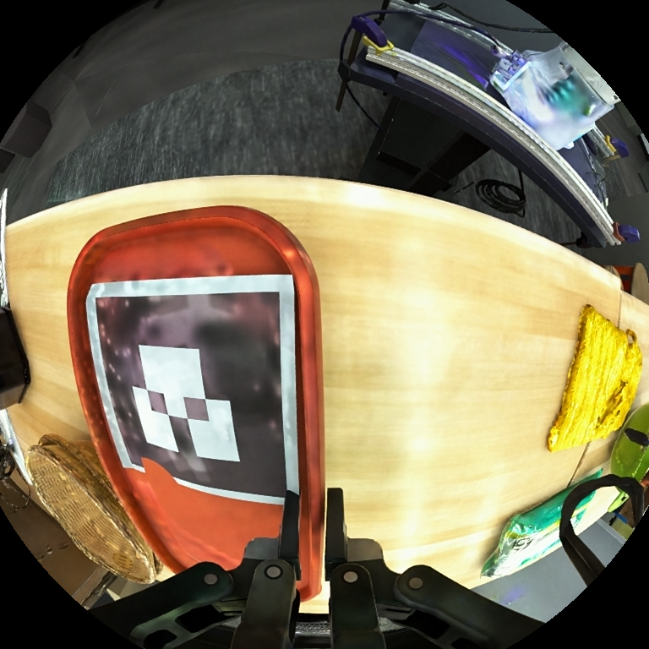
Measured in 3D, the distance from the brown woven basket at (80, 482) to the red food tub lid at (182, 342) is 16.6 centimetres.
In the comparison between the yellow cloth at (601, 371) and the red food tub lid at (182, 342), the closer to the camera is the red food tub lid.
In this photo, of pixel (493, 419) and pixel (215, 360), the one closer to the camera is pixel (215, 360).
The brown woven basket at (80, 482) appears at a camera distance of 9.8 centimetres.
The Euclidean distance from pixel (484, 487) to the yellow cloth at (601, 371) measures 21.3 centimetres.
